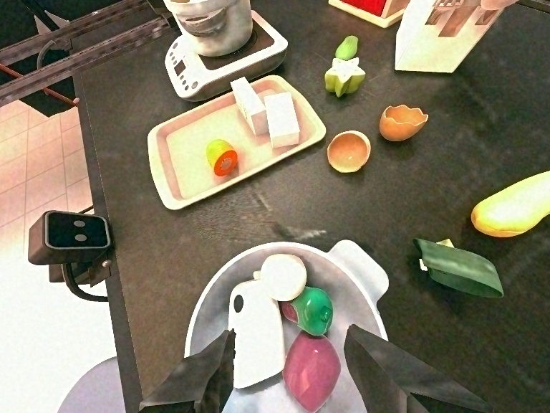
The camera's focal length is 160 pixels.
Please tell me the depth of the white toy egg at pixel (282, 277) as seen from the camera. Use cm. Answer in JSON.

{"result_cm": 11.5}

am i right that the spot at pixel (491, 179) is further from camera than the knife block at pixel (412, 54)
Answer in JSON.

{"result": false}

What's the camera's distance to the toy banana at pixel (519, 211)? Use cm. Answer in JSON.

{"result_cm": 12.0}

